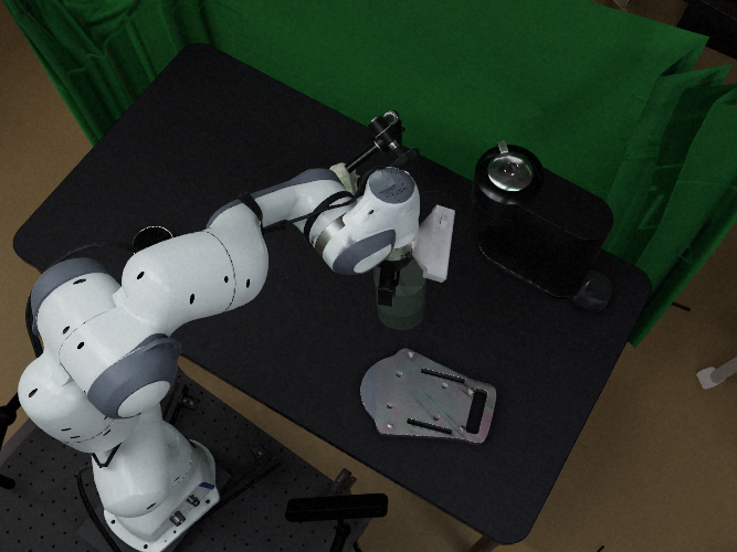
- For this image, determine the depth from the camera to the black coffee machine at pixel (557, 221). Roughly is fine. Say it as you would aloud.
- One hundred fifty-six centimetres
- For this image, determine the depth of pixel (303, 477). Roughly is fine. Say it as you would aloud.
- One hundred sixty-seven centimetres
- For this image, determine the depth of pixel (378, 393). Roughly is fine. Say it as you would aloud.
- One hundred seventy-two centimetres
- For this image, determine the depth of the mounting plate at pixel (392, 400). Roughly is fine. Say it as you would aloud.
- One hundred seventy-one centimetres
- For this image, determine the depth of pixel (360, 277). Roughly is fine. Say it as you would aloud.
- One hundred eighty-five centimetres
